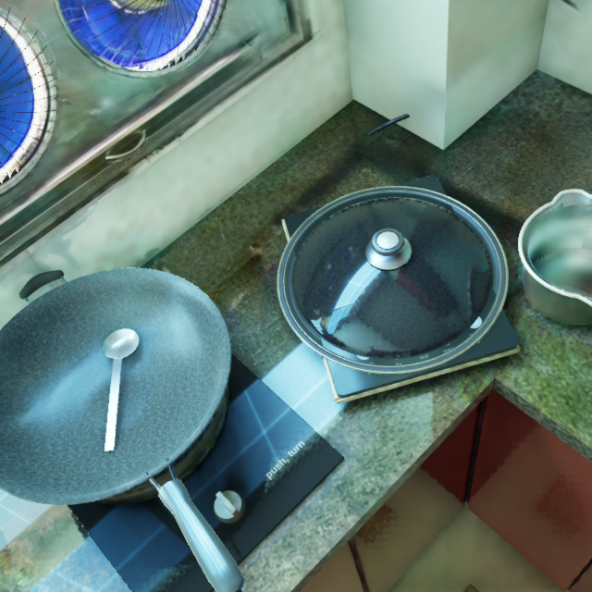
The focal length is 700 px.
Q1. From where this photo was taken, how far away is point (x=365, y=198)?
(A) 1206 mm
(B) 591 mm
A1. (A) 1206 mm

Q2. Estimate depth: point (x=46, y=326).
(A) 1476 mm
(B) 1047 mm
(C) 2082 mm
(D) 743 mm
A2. (B) 1047 mm

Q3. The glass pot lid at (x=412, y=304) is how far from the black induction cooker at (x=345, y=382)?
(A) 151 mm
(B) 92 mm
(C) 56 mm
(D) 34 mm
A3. (A) 151 mm

